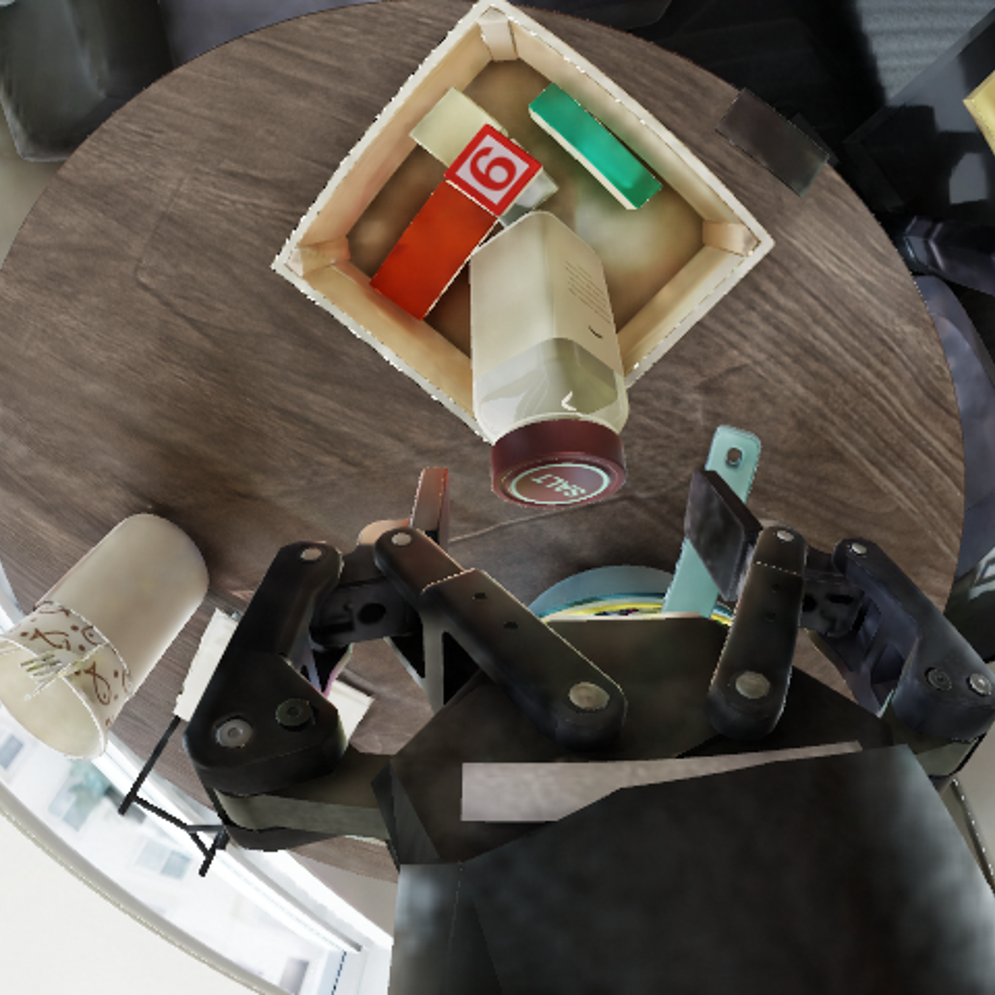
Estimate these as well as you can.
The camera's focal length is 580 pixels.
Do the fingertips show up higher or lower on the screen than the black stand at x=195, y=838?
The fingertips are higher in the image.
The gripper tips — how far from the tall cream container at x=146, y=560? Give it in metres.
That's about 0.261 metres.
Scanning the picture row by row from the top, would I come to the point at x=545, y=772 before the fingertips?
No.
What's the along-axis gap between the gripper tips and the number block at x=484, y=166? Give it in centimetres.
5.5 centimetres forward.
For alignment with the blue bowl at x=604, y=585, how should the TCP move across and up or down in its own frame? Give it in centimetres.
Move the gripper 3.4 centimetres right and 8.0 centimetres down.
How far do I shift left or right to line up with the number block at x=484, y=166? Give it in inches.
Just about 1.0 inches left.
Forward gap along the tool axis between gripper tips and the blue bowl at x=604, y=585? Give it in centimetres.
Something like 6.0 centimetres.
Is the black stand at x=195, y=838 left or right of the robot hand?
Looks like left.
